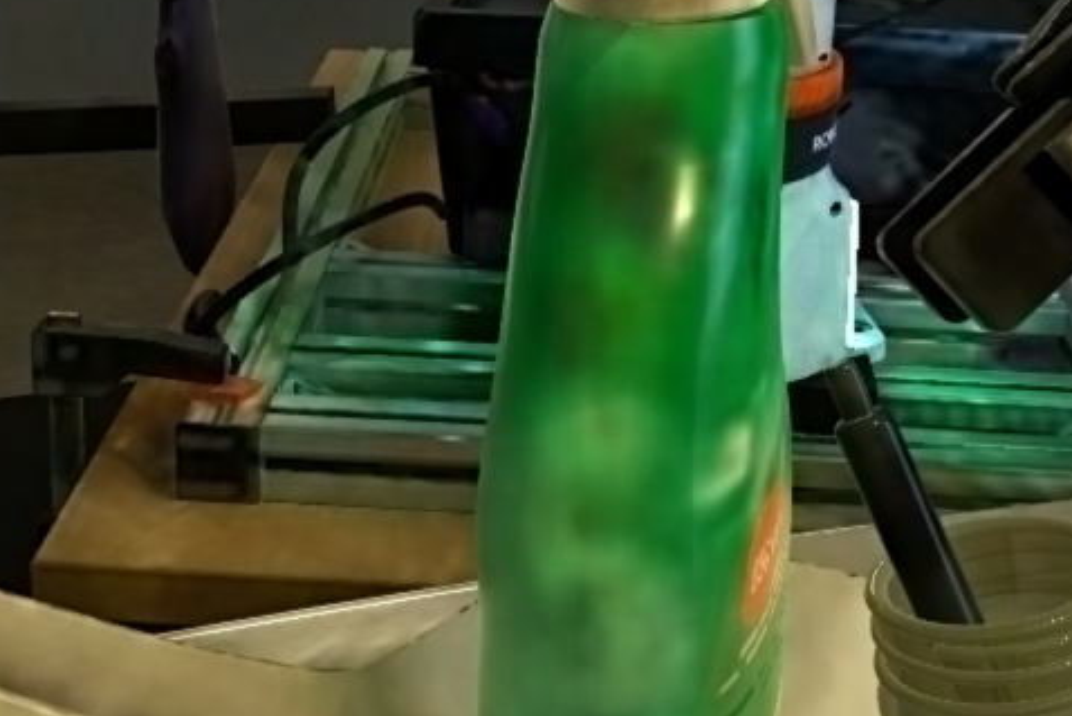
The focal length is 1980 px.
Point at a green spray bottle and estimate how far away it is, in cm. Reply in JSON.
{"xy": [660, 297], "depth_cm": 27.5}
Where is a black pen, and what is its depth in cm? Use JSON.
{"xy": [918, 546], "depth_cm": 32.9}
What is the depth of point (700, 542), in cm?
27.3
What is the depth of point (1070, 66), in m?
0.362
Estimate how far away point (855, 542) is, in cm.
55.7
